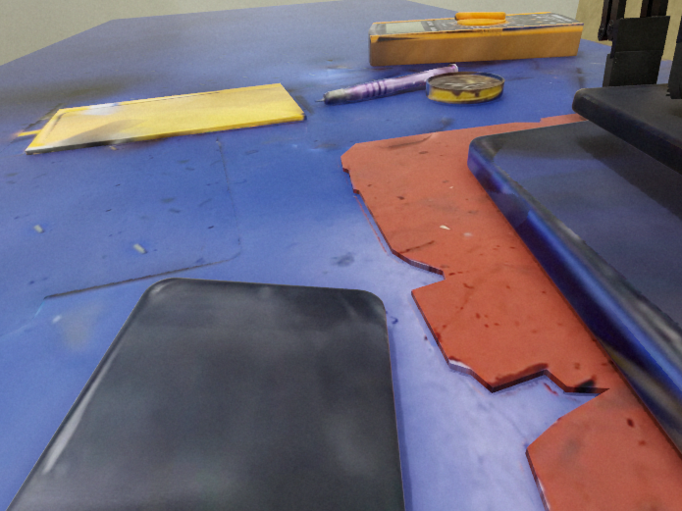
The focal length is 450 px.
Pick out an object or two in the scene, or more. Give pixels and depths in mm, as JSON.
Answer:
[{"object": "yellow packet", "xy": [119, 129], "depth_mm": 287}, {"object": "round shallow tin", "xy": [469, 86], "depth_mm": 306}]

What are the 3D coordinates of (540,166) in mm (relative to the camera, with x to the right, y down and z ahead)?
(75, -34, 171)

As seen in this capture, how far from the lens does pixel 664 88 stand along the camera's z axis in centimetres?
17.6

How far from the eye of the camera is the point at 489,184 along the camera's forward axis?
0.178m

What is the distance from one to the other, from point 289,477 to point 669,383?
76 millimetres

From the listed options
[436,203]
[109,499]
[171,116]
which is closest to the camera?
[109,499]

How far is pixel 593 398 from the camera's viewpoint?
10.0 cm

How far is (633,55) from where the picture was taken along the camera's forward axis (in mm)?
184

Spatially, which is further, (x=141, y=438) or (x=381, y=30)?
(x=381, y=30)

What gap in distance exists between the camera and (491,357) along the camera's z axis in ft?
0.367

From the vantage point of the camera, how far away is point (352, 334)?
110 millimetres

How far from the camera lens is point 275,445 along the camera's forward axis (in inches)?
3.37

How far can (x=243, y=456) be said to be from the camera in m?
0.084

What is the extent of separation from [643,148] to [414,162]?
96 mm

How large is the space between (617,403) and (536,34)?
37.6cm

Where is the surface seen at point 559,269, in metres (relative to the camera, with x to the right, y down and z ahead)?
(0.062, 0.004, 0.128)

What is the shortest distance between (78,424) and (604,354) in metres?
0.122

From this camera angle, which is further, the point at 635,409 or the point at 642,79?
the point at 642,79
